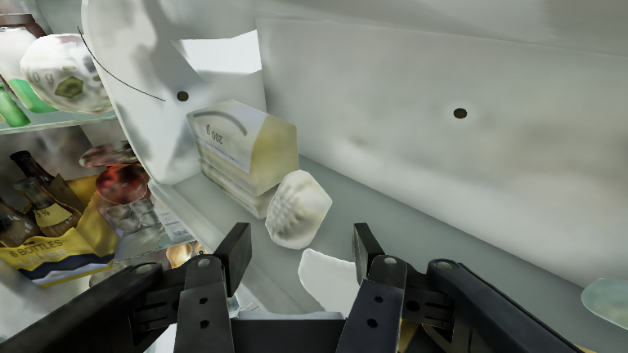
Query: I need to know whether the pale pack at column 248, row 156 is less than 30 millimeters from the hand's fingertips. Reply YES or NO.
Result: NO
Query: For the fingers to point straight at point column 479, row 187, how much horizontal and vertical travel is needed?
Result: right by 108 millimeters / up by 26 millimeters
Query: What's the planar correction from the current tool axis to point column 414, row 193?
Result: right by 81 millimeters / up by 14 millimeters
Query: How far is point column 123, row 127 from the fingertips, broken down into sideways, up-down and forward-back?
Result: left by 135 millimeters / up by 62 millimeters / forward by 48 millimeters
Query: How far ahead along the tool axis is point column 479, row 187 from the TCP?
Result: 9 millimeters
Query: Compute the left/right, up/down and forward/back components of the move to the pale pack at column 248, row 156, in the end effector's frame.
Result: left by 33 millimeters / up by 45 millimeters / forward by 13 millimeters
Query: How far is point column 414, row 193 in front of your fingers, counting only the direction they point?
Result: 40 millimeters
